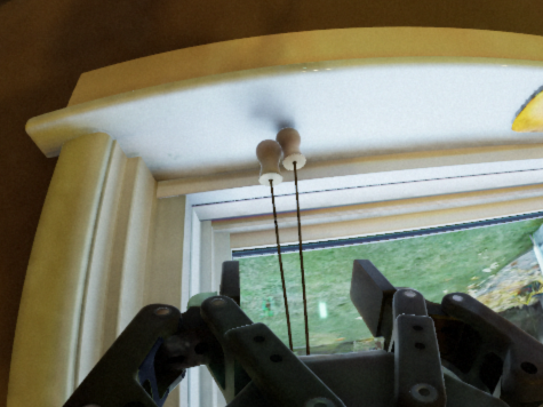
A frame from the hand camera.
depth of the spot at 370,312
14 centimetres

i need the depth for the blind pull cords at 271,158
24 centimetres

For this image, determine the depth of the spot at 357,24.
32 centimetres

